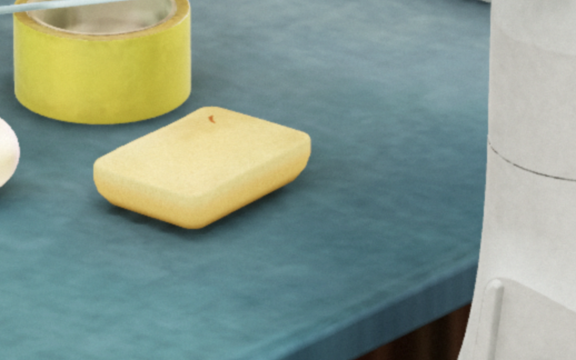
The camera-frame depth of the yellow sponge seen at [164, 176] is 292 cm.
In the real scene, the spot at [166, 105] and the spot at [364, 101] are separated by 12 cm, point to point.
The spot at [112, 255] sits 290 cm from the camera.
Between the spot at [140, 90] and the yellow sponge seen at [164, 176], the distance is 14 cm.
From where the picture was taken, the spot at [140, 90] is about 306 cm away.
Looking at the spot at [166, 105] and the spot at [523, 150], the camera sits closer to the spot at [523, 150].
